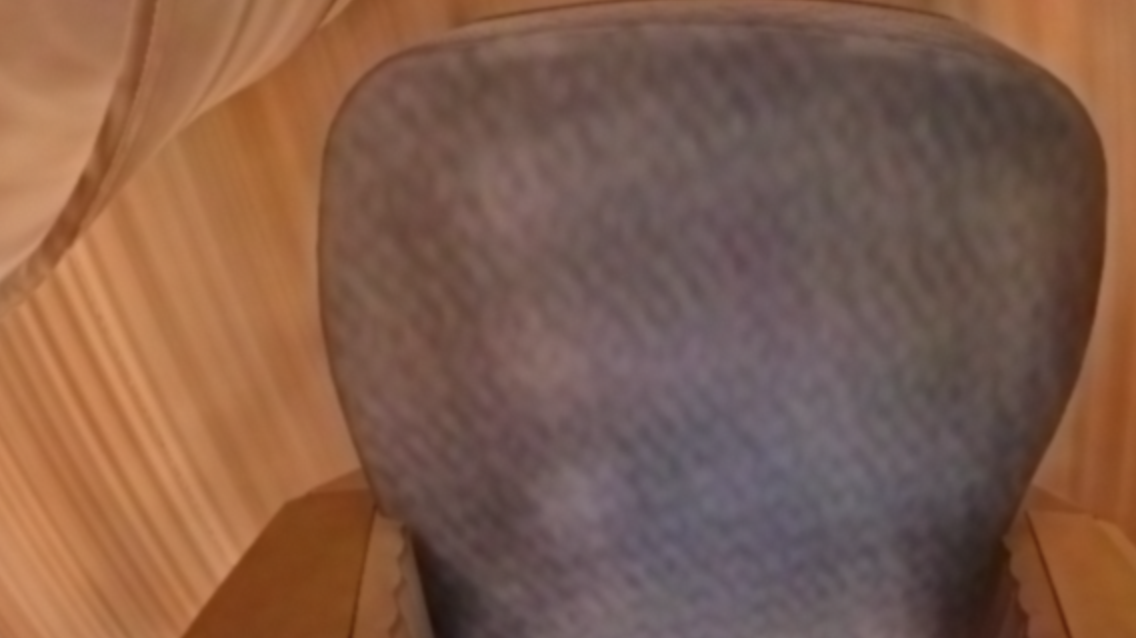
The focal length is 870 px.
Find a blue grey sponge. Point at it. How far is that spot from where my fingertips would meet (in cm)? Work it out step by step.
Where the fingertips would meet: pixel (702, 510), depth ≈ 11.6 cm
Blue grey sponge: pixel (689, 233), depth ≈ 7.2 cm
Ahead = object depth - fingertip depth = 7.2 - 11.6 = -4.4 cm
Right of the fingertips ≈ -0.3 cm
Down from the fingertips ≈ -2.8 cm
Distance = sqrt(ahead^2 + right^2 + down^2) = sqrt((-4.4)^2 + (-0.3)^2 + (-2.8)^2) = 5.2 cm
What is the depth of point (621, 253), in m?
0.07
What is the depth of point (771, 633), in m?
0.10
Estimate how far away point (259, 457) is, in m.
0.21
